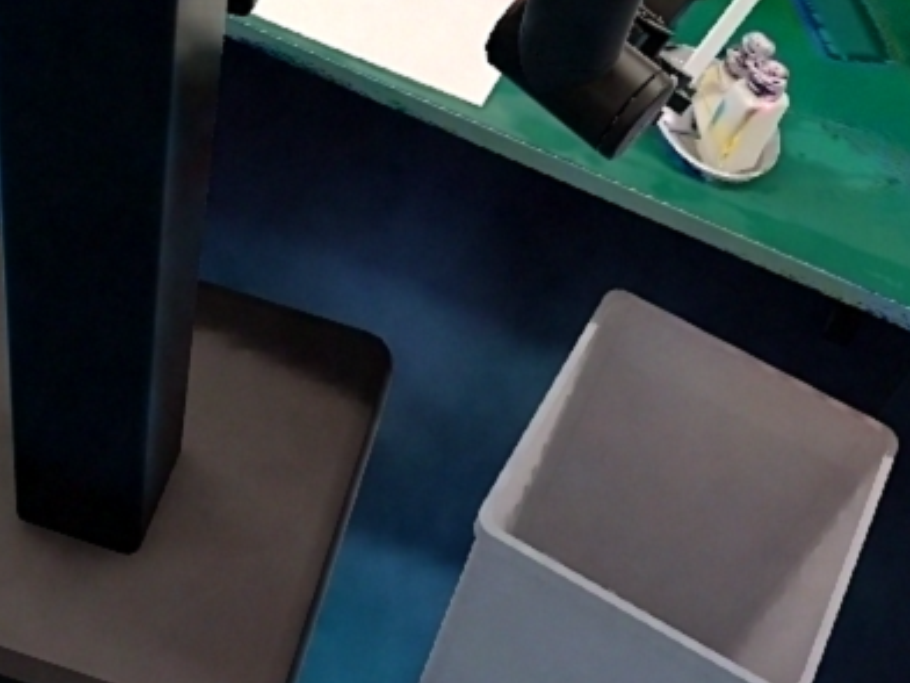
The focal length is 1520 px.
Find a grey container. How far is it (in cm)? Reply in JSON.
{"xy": [658, 472], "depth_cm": 185.9}
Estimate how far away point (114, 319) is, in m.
1.394
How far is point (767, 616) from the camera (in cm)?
180.7
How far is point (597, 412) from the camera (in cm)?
184.5
